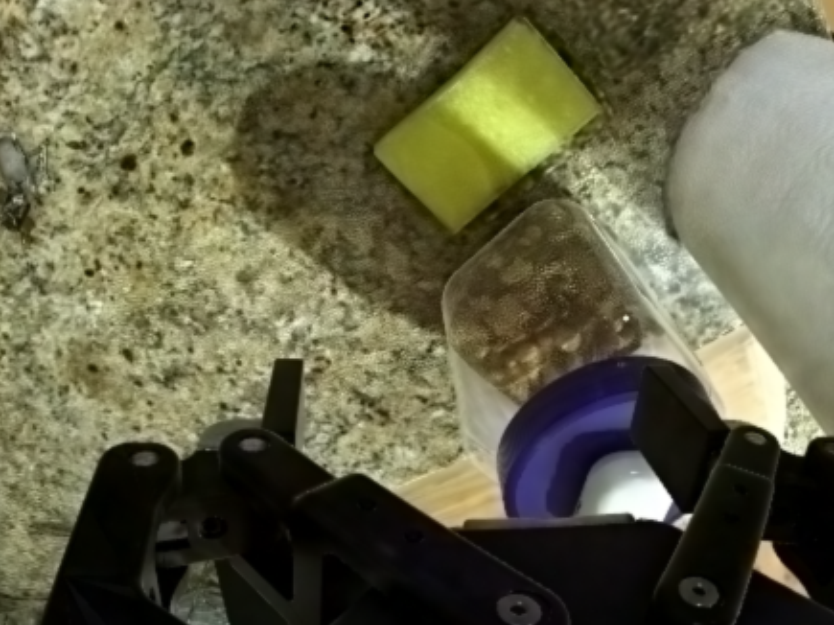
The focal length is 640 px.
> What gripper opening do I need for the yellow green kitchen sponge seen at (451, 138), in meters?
Around 0.070 m across.
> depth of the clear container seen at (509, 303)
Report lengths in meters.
The camera is 0.334 m from the clear container seen at (509, 303).
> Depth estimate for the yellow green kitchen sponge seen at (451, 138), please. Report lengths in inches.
The camera is 13.8 in from the yellow green kitchen sponge seen at (451, 138).
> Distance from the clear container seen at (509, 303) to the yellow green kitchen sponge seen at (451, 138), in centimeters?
Roughly 9.8 cm.
